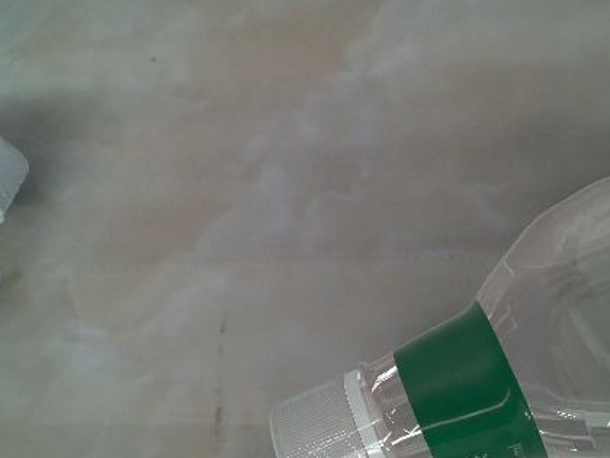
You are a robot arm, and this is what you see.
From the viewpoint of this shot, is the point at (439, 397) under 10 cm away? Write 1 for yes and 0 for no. 0
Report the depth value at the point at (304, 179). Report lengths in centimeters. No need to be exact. 24 cm from the camera.
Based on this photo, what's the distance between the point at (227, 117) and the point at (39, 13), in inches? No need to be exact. About 3 in.
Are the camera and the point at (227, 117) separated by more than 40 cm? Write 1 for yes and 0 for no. 0
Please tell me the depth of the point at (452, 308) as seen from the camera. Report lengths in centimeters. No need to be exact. It's about 21 cm away.
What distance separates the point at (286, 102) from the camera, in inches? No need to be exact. The point at (286, 102) sits about 10 in away.
